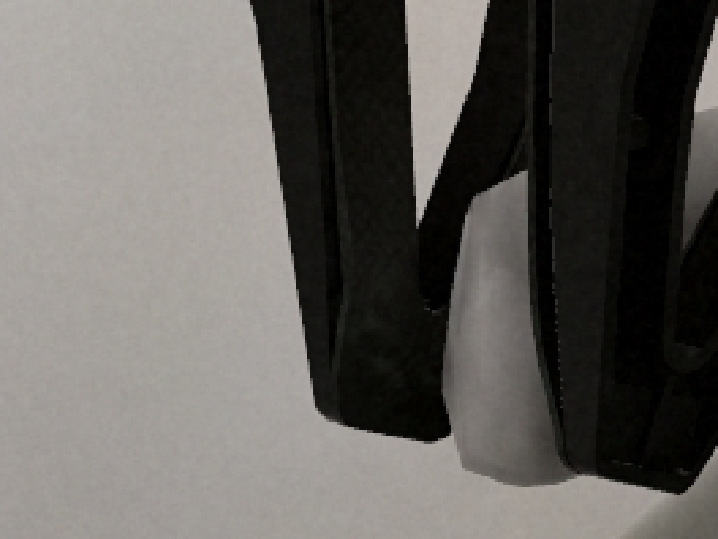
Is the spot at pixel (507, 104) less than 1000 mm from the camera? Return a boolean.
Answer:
True
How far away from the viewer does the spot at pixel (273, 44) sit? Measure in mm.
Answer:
From the lens, the spot at pixel (273, 44) is about 603 mm away.
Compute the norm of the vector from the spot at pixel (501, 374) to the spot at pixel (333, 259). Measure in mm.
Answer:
Between the spot at pixel (501, 374) and the spot at pixel (333, 259), the distance is 19 mm.
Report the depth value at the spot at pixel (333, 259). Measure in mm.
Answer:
The spot at pixel (333, 259) lies at roughly 604 mm from the camera.
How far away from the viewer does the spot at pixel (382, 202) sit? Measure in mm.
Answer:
The spot at pixel (382, 202) is at a depth of 604 mm.
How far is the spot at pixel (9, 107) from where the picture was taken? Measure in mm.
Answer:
From where the picture was taken, the spot at pixel (9, 107) is about 1757 mm away.
